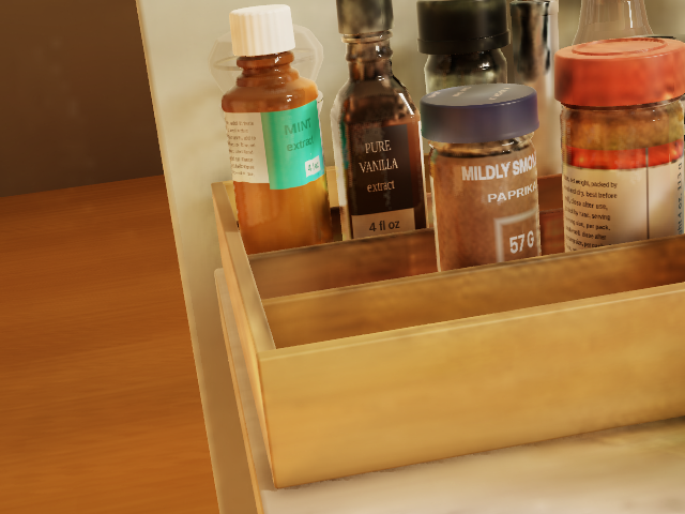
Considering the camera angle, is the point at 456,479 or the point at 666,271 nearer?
the point at 456,479

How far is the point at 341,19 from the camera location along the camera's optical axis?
1.683 feet

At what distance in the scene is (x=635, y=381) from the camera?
406 mm

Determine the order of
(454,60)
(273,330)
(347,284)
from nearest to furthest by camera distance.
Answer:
(273,330)
(347,284)
(454,60)

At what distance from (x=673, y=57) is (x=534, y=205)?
82 mm

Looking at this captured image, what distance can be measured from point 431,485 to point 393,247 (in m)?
0.152

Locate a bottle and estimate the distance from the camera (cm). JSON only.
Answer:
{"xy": [282, 197], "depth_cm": 51.2}

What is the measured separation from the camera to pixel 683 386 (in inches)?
16.13

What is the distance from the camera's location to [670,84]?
1.491ft

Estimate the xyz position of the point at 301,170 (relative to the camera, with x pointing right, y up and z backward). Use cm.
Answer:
(-1.9, 4.0, -51.0)

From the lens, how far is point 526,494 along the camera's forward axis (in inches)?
14.76

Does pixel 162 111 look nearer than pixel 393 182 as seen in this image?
No

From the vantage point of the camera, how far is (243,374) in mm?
495

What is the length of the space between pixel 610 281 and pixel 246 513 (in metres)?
0.334

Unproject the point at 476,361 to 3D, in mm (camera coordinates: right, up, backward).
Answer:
(48, -37, -392)

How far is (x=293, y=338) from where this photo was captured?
44.8cm

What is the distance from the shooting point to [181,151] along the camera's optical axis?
62.8cm

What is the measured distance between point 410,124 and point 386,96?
0.017 meters
